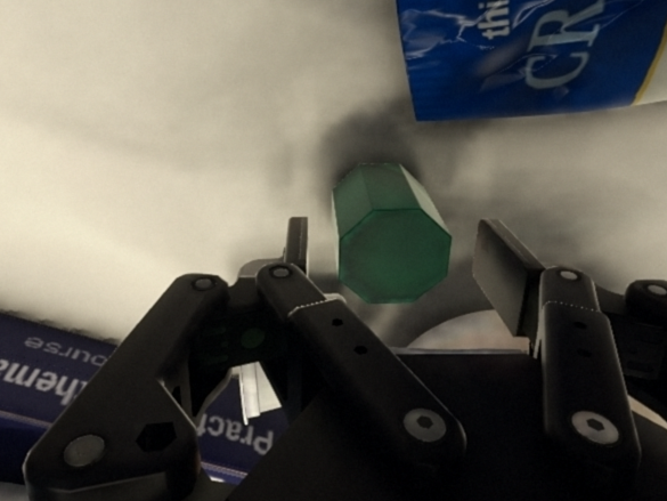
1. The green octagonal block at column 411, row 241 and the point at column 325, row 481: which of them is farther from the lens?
The green octagonal block at column 411, row 241 is more distant.
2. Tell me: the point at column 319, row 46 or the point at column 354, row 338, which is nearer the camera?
The point at column 354, row 338 is closer.
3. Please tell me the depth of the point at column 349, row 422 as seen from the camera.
85 millimeters from the camera.
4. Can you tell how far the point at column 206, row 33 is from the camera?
It's 158 millimeters away.
